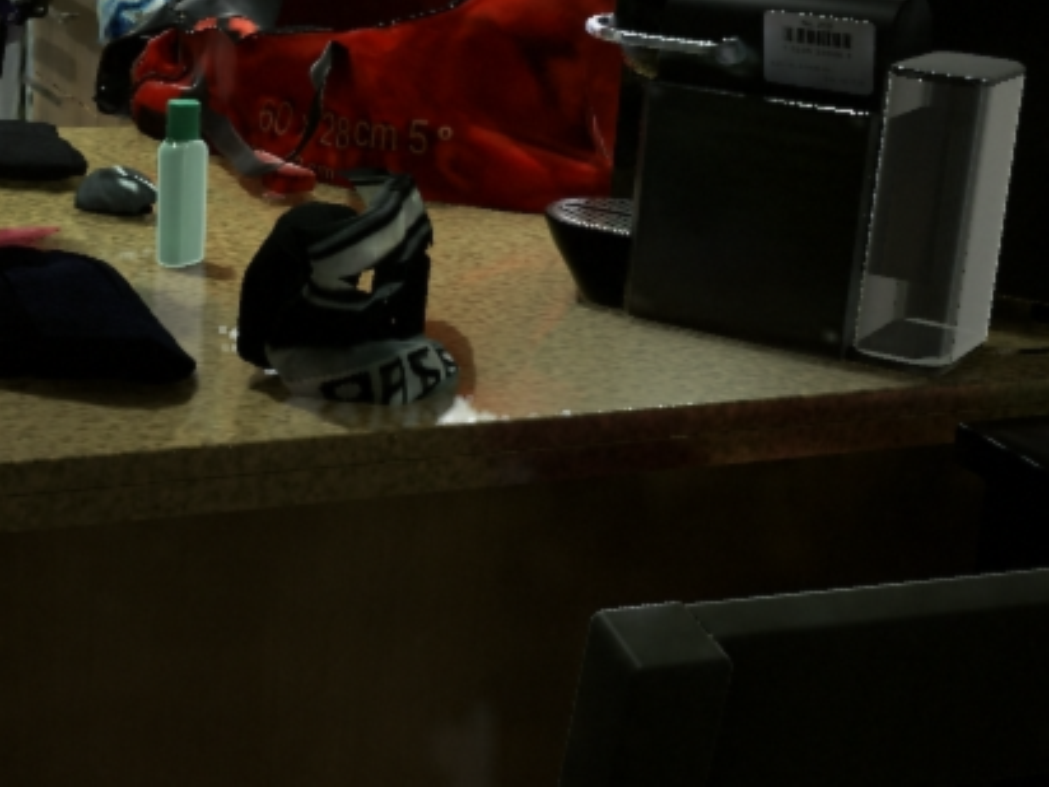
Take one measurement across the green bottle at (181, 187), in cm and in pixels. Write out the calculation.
Physical size ≈ 8.9 cm
Opposite edges: (179, 267), (183, 140)
Apparent size = √((183 − 179)² + (267 − 140)²) = 127 px
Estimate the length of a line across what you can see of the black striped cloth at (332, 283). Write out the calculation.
Physical size ≈ 12.8 cm
Opposite edges: (317, 201), (356, 402)
Apparent size = √((356 − 317)² + (402 − 201)²) = 205 px
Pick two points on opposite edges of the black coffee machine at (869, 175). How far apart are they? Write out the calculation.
Physical size ≈ 23.7 cm
Opposite edges: (639, 132), (1005, 201)
Apparent size = √((1005 − 639)² + (201 − 132)²) = 372 px
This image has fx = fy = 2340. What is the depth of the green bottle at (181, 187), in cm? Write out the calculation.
Distance = focal length × physical size / apparent size = 2340 × 8.9 / 127 = 164.0 cm
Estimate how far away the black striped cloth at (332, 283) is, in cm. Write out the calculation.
Distance = focal length × physical size / apparent size = 2340 × 12.8 / 205 = 146.1 cm
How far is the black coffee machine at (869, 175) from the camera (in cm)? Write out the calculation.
Distance = focal length × physical size / apparent size = 2340 × 23.7 / 372 = 149.1 cm
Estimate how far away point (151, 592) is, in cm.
159.2
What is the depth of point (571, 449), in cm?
137.4
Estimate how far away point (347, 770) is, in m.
1.694
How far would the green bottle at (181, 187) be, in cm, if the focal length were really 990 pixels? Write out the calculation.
Distance = focal length × physical size / apparent size = 990 × 8.9 / 127 = 69.4 cm
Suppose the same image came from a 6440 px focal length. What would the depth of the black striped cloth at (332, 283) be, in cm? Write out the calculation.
Distance = focal length × physical size / apparent size = 6440 × 12.8 / 205 = 402.1 cm
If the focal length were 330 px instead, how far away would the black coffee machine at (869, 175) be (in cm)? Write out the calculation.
Distance = focal length × physical size / apparent size = 330 × 23.7 / 372 = 21.0 cm
